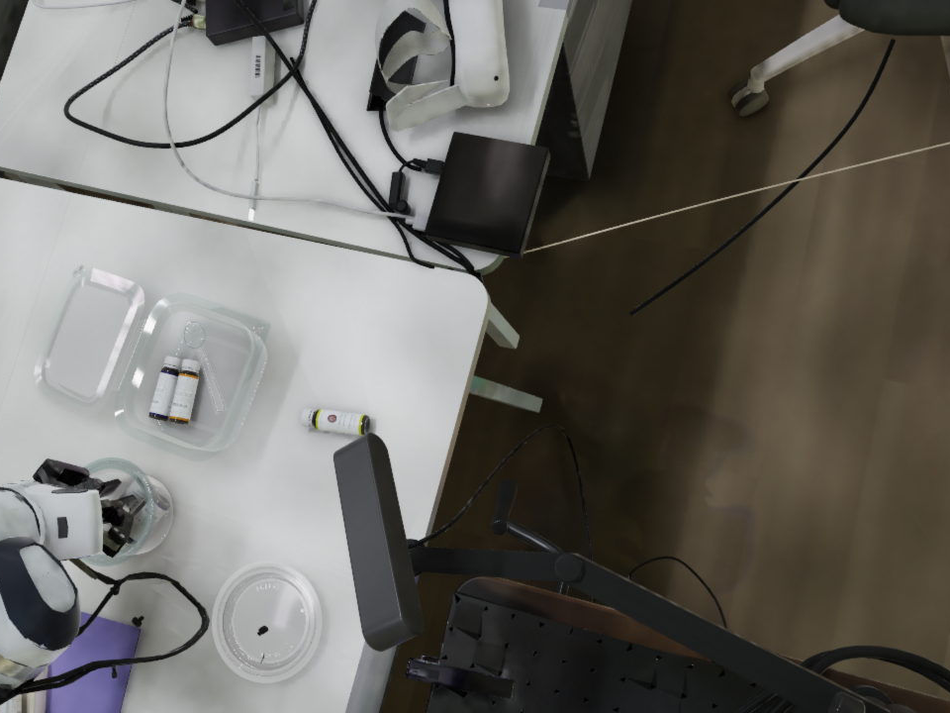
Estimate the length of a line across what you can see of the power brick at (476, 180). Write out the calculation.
Actual size ≈ 13.4 cm
Edge pixels: (463, 247), (486, 136)
Apparent size = sqrt((486 - 463)^2 + (247 - 136)^2) = 113 px
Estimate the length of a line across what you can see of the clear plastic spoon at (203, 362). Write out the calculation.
Actual size ≈ 12.4 cm
Edge pixels: (190, 321), (220, 412)
Apparent size = sqrt((220 - 190)^2 + (412 - 321)^2) = 96 px
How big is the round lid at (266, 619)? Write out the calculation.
Actual size ≈ 13.4 cm
Edge pixels: (266, 560), (266, 683)
Apparent size = 683 - 560 = 123 px
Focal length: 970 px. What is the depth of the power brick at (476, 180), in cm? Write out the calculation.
Depth = focal length * actual size / apparent size = 970 * 13.4 / 113 = 115.0 cm
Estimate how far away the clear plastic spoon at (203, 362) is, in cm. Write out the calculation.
Depth = focal length * actual size / apparent size = 970 * 12.4 / 96 = 125.3 cm
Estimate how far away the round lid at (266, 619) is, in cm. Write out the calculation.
Depth = focal length * actual size / apparent size = 970 * 13.4 / 123 = 105.7 cm
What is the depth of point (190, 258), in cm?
123.8
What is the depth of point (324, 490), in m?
1.13
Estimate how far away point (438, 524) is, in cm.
181.4
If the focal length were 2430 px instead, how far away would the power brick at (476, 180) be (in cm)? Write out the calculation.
Depth = focal length * actual size / apparent size = 2430 * 13.4 / 113 = 288.2 cm
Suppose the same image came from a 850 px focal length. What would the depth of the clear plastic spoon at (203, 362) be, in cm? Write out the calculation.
Depth = focal length * actual size / apparent size = 850 * 12.4 / 96 = 109.8 cm
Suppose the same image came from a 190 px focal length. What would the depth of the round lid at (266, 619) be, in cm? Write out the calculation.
Depth = focal length * actual size / apparent size = 190 * 13.4 / 123 = 20.7 cm
